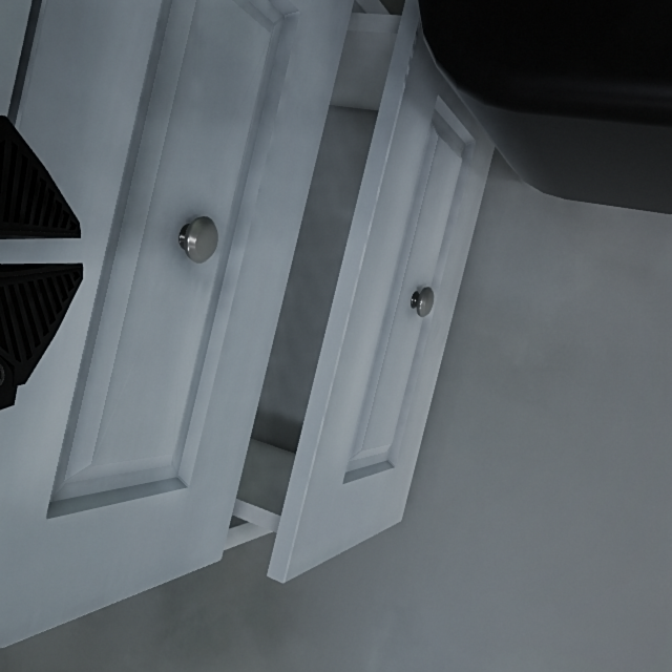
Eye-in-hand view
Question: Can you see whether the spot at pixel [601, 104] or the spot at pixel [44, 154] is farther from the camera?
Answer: spot at pixel [601, 104]

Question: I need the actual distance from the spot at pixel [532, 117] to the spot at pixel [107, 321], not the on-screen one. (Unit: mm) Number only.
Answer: 237

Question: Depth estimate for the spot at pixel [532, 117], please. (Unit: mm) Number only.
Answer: 383

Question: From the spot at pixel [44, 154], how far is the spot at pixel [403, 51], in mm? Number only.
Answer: 252

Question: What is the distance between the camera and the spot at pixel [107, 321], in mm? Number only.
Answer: 341

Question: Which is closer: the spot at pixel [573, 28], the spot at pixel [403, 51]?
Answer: spot at pixel [573, 28]

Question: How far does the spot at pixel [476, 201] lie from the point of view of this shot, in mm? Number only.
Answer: 643

